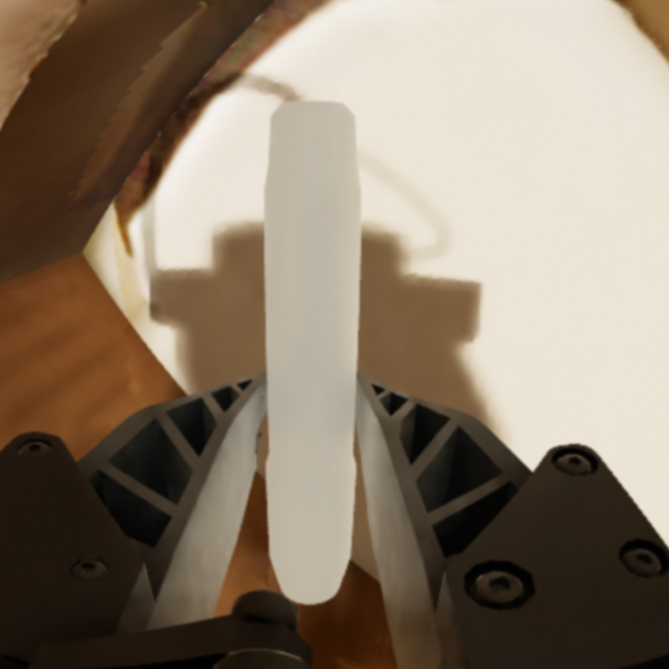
1. The light grey tube located at (329, 296) to the spot at (613, 430), how far? A rough figure will do.
21 cm
2. From this vantage point, how far off is the spot at (668, 661)? A rough figure will do.
3 cm
3. Camera-wise, the spot at (57, 17) or the spot at (613, 430), which is closer?
The spot at (57, 17)
4. When you look at this photo, can you tell me which of the two, the spot at (463, 383) or the spot at (225, 507), is positioned farther away from the camera that took it?
The spot at (463, 383)
5. What distance is there between the spot at (225, 507) and the spot at (57, 17)? A rough figure will do.
8 cm
